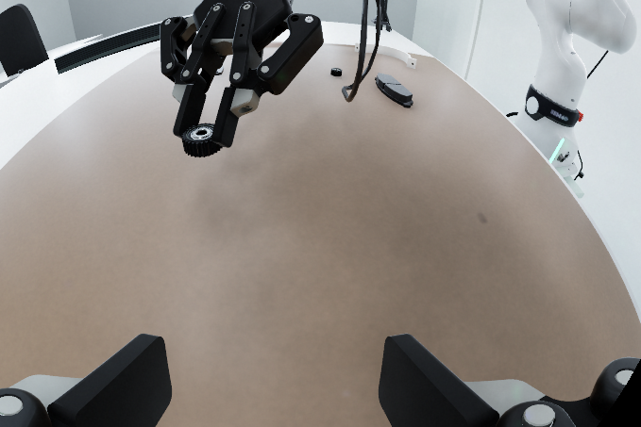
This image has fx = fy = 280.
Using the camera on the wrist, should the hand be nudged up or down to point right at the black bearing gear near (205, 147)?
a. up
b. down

a.

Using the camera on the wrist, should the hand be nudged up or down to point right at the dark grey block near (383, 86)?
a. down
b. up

b.

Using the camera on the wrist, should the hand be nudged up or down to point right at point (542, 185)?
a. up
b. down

a.

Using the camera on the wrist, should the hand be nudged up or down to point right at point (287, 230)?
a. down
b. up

b.

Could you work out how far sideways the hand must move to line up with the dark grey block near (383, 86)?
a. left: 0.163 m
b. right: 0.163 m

b.

